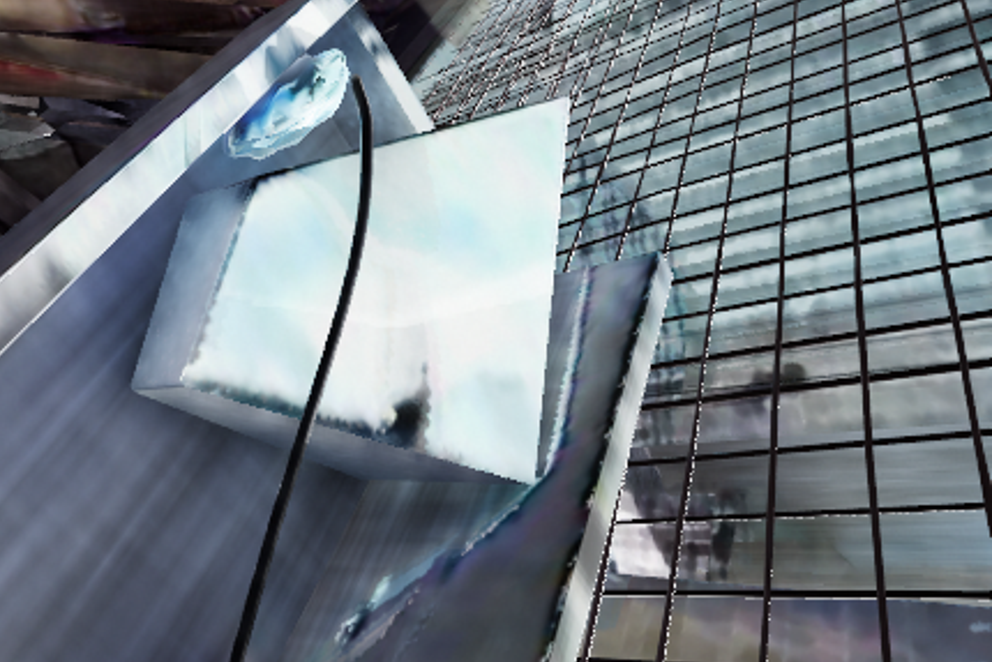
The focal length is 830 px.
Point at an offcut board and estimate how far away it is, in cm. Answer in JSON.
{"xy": [26, 65], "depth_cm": 73.1}
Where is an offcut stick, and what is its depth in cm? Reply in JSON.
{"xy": [3, 190], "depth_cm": 68.0}
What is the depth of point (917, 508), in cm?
24.0
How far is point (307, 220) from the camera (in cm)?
26.4
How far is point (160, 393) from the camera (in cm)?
25.2
